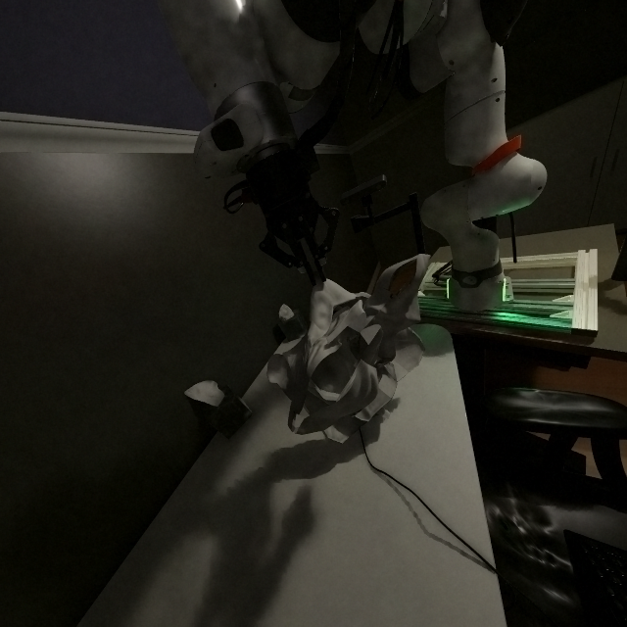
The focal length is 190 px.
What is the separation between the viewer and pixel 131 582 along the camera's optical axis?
453mm

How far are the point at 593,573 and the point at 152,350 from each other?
1.149m

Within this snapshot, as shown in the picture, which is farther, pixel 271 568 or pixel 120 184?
pixel 120 184

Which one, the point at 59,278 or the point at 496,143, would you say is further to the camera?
the point at 59,278

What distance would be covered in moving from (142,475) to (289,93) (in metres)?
0.960

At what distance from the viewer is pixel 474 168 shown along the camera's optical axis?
1.490 feet

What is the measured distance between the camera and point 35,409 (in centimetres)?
42.8

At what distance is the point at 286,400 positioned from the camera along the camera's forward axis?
2.352 feet

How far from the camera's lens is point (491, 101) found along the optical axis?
0.399 metres

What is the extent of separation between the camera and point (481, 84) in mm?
391

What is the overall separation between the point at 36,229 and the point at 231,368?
2.160 ft

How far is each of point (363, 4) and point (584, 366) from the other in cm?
86.5

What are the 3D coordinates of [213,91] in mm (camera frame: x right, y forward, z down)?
(-103, 193, -229)

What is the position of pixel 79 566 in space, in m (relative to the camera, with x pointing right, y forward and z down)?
(-0.567, 0.455, 0.614)

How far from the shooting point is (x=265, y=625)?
1.067 feet

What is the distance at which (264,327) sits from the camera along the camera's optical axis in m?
0.999
